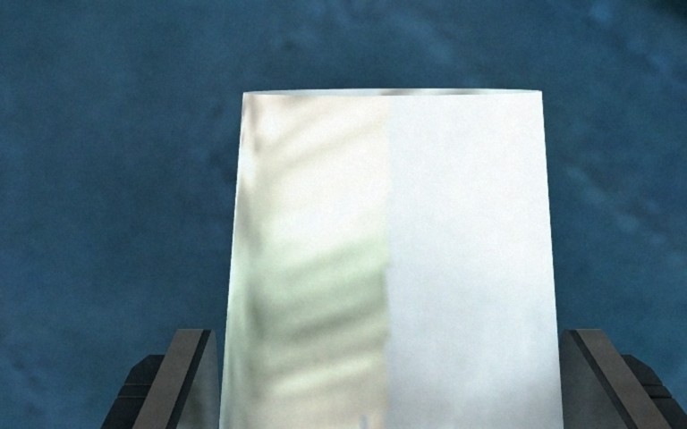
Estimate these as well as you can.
From this vantage point, how far off is the point at (91,159)?
Options: 7.7 inches | 18.2 inches | 5.0 inches | 11.8 inches
Answer: 7.7 inches
What depth does the camera see the point at (423,407) at?
Options: 8.9 inches | 4.5 inches
Answer: 4.5 inches
Depth of the point at (68,261) from the viewer?
Options: 23.5 inches | 4.7 inches | 13.7 inches | 8.0 inches
Answer: 8.0 inches
Looking at this photo, what's the depth of the point at (547,373)?
Options: 1.1 inches | 0.5 inches | 4.9 inches | 2.4 inches
Answer: 4.9 inches
